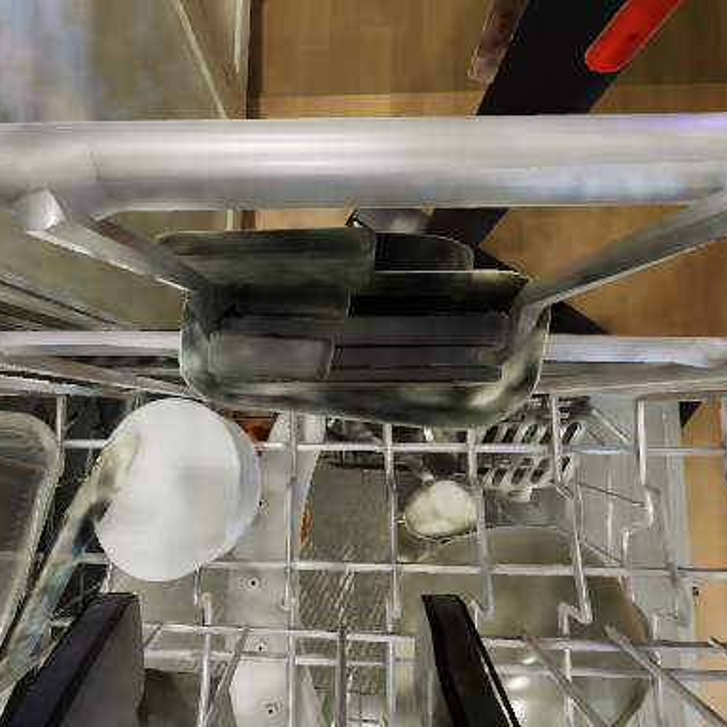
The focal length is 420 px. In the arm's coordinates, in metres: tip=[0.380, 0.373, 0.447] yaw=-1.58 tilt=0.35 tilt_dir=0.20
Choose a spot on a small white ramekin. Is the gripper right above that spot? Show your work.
Small white ramekin: at (184, 447)
Going straight down, the gripper lands at: (334, 439)
Offset right in the image: about -0.053 m
Offset up in the image: about 0.027 m
Image right, in the arm's axes = (cos(yaw), sin(yaw)) = (cos(-1.58), sin(-1.58)) = (-0.009, -1.000)
Image up, in the arm's axes = (-sin(yaw), cos(yaw)) = (1.000, -0.009)
Move = offset right * image right + offset up * image up = -0.053 * (-0.009, -1.000) + 0.027 * (1.000, -0.009) = (0.027, 0.053) m
Goal = tip + move = (0.380, 0.373) + (0.027, 0.053) = (0.407, 0.426) m
Distance to move = sqrt(0.027^2 + 0.053^2) = 0.059 m
Lined up (within 0.02 m)? 0.059 >= 0.02, so no
